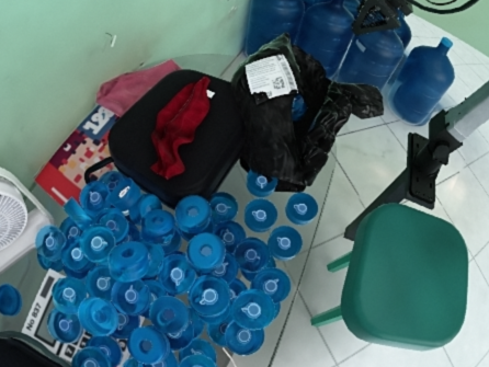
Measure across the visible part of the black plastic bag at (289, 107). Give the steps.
Actual size ≈ 24.8 cm
Edge pixels: (243, 60), (331, 149)
Size in pixels = √((331 − 243)² + (149 − 60)²) = 125 px
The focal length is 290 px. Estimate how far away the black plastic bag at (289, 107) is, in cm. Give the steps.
Distance from the camera = focal length × actual size / size in pixels = 290 × 24.8 / 125 = 57.5 cm
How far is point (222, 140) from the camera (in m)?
0.499
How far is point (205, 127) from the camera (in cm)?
50.3
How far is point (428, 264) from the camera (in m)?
0.533
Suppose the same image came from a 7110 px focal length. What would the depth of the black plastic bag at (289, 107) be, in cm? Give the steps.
Distance from the camera = focal length × actual size / size in pixels = 7110 × 24.8 / 125 = 1410.6 cm
